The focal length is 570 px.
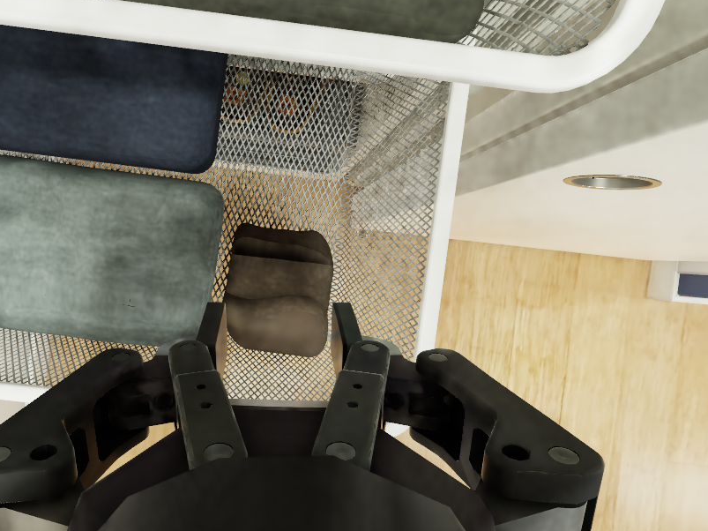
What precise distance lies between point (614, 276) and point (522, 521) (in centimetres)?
145.1

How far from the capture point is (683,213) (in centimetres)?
57.7

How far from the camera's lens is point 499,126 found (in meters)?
0.51

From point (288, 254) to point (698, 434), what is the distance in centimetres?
140.7

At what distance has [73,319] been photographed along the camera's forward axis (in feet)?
1.36

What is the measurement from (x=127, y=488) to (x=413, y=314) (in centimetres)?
128.6

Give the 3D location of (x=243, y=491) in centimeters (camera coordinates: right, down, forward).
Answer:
(-1.5, 3.1, 7.5)

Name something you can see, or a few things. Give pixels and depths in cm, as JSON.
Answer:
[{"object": "brown folded cloth", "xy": [278, 264], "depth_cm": 46.2}, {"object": "folded grey green cloth", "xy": [26, 267], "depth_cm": 40.4}]

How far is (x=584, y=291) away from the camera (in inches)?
56.82

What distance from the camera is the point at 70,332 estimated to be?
41.8 centimetres

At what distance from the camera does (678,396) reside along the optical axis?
1.49 metres

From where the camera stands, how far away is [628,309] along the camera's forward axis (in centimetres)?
146.1

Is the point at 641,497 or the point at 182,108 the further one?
the point at 641,497

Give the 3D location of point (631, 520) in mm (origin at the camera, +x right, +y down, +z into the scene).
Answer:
(662, 620, 1477)

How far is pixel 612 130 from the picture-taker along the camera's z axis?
1.122ft

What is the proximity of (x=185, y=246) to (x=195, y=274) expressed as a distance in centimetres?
2.4

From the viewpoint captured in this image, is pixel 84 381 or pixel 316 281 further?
pixel 316 281

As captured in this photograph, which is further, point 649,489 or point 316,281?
point 649,489
